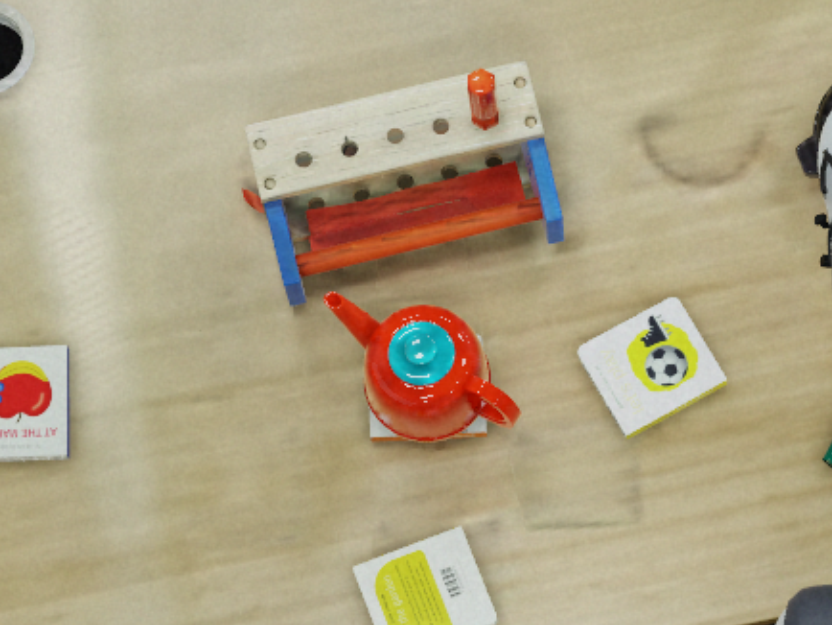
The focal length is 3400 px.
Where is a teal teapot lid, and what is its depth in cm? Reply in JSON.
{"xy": [422, 342], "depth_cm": 284.6}
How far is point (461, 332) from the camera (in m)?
2.87
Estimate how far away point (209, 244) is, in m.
3.01
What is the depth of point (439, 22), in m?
3.07
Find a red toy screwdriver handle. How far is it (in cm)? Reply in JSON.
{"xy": [482, 108], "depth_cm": 285.3}
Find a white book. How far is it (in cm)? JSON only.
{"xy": [645, 384], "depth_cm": 292.3}
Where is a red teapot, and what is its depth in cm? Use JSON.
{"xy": [470, 401], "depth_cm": 287.4}
